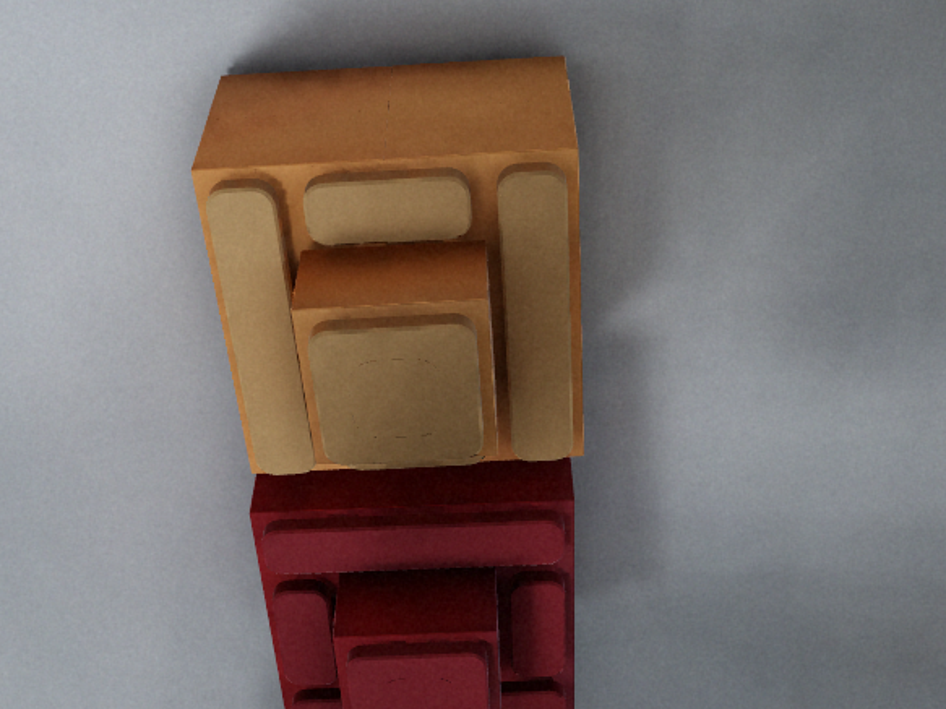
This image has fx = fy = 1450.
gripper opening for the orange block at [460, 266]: 3.1 centimetres.
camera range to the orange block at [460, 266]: 12.0 centimetres.
